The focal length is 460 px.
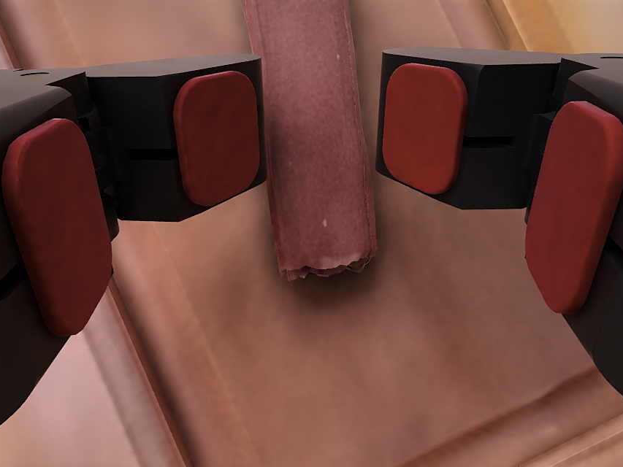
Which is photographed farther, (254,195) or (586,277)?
(254,195)

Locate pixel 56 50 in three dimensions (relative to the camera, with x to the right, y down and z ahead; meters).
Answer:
(-0.105, -0.075, 0.182)

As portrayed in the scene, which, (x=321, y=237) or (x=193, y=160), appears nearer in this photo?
(x=193, y=160)

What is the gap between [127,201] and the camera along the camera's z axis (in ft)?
0.394

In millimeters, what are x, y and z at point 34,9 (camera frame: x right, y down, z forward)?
(-115, -93, 183)

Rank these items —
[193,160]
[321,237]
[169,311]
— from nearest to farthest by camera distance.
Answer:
[193,160] → [321,237] → [169,311]

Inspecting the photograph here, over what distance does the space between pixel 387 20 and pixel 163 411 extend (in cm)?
18.0

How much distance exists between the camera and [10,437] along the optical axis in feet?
0.517

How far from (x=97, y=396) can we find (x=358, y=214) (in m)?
0.115

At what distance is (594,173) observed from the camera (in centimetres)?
7.0

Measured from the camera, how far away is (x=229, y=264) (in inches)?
7.00

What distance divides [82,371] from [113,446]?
2.9 cm

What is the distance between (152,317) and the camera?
18.0cm

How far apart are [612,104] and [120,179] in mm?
106

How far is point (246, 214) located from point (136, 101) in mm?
78

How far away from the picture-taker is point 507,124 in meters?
0.117

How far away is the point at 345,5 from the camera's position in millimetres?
169

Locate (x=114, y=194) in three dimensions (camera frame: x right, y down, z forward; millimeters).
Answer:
(-53, -10, 120)

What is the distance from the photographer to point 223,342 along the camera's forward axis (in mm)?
176

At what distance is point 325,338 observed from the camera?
17.9cm

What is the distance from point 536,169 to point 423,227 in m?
0.070

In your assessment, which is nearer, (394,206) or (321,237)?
(321,237)

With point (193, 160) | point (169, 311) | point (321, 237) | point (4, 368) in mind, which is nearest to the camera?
point (4, 368)
